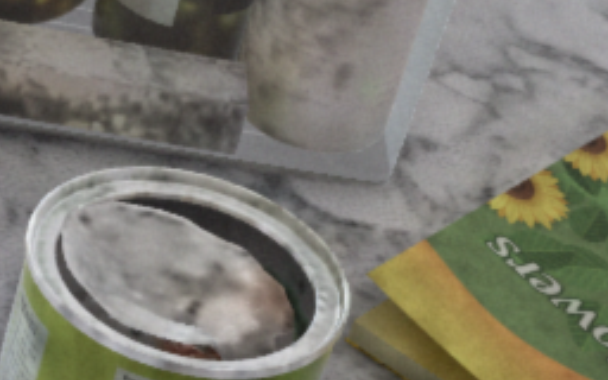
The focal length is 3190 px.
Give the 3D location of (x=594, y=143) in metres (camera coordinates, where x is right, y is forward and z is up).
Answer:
(0.091, 1.003, 0.015)

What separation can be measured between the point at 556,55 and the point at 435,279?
0.186 meters

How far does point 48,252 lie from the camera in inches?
32.10

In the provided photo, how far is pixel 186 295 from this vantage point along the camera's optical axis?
0.829m

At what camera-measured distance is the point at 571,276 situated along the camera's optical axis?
94.8 centimetres

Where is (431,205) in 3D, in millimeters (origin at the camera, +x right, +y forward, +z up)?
(39, 991, -5)

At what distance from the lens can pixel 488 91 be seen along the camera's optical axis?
3.460 ft

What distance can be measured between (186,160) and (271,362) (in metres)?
0.184

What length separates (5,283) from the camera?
903 millimetres

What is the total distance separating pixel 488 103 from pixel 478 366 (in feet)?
0.552

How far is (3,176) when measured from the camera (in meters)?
0.945

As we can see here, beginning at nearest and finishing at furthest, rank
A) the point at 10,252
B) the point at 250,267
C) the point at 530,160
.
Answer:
the point at 250,267 → the point at 10,252 → the point at 530,160

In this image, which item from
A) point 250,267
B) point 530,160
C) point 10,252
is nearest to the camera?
point 250,267

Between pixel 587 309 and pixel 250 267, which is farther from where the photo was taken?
pixel 587 309

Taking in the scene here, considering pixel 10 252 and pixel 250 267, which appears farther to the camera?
pixel 10 252

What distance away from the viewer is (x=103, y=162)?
0.964 metres

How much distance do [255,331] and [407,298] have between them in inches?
3.69

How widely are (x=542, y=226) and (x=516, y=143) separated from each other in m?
0.077

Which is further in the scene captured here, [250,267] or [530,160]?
[530,160]

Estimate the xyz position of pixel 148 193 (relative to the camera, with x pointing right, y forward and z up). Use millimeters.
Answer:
(-41, 849, -1)

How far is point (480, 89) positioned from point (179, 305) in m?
0.254

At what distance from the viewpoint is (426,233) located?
97.7cm

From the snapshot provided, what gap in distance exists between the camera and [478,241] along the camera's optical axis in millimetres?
942
